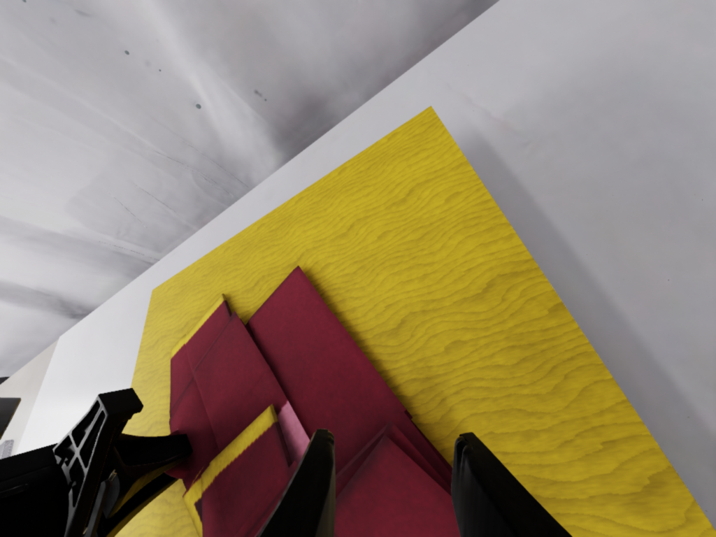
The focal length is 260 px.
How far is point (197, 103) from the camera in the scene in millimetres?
485

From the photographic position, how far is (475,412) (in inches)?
5.91

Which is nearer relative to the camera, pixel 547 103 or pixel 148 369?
pixel 547 103

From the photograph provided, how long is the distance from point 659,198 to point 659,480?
211 millimetres

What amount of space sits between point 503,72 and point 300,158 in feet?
1.13

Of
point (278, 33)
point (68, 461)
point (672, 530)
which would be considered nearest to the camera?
point (672, 530)

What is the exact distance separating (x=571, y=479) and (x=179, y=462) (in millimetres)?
288

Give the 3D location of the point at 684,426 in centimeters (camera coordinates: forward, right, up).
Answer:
(16.3, 20.5, -9.9)

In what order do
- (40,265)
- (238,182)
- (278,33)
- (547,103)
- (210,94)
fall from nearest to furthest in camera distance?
(547,103), (278,33), (210,94), (238,182), (40,265)

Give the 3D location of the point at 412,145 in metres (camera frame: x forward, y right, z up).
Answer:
(0.251, 0.053, 0.119)

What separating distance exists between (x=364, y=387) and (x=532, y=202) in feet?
0.78

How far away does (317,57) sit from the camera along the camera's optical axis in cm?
47.2

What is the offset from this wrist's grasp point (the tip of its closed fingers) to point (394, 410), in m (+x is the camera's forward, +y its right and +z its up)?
(0.093, 0.014, -0.037)

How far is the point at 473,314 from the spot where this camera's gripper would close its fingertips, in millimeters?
120

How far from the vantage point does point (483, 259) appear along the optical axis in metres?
0.18

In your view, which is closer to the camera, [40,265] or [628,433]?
[628,433]

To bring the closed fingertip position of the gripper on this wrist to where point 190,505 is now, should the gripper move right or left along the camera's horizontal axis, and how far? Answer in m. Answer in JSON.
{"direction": "left", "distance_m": 0.151}

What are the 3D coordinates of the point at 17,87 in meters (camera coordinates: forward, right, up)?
(0.410, -0.539, 0.287)

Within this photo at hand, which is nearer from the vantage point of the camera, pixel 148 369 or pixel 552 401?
pixel 552 401

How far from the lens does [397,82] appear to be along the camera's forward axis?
43.5cm

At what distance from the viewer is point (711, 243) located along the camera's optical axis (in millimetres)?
186

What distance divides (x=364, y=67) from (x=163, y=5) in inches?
12.59

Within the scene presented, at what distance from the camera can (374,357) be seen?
192 millimetres

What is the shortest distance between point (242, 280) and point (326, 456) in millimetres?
283

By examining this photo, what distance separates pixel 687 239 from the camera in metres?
0.19

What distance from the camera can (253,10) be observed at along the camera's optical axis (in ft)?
1.29

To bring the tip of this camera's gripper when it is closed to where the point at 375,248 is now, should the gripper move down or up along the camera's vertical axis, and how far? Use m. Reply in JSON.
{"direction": "up", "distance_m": 0.070}
